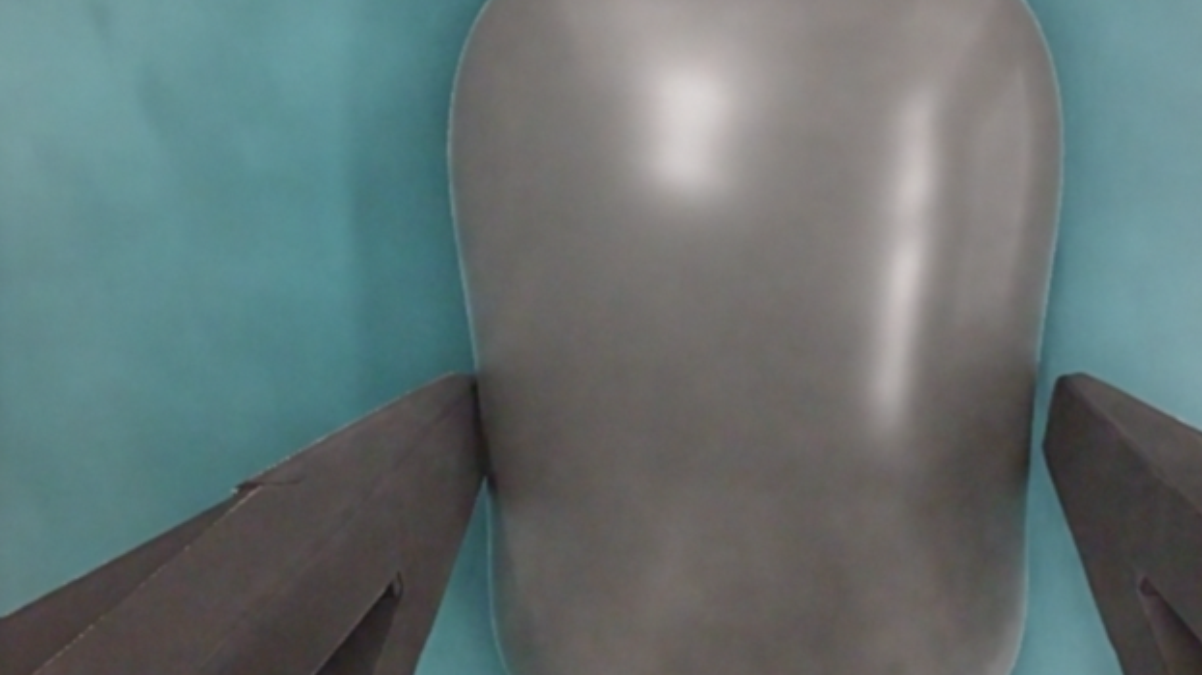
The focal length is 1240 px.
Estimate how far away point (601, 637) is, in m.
0.13
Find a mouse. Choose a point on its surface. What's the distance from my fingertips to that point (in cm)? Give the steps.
Where the fingertips would meet: at (758, 408), depth ≈ 13.3 cm
Mouse: at (793, 218), depth ≈ 11.2 cm
Forward = object depth − fingertip depth = 11.2 − 13.3 = -2.1 cm
Right of the fingertips ≈ 0.3 cm
Down from the fingertips ≈ -1.9 cm
Distance = √(forward² + right² + down²) = √((-2.1)² + 0.3² + (-1.9)²) = 2.8 cm
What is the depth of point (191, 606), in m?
0.09
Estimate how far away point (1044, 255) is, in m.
0.12
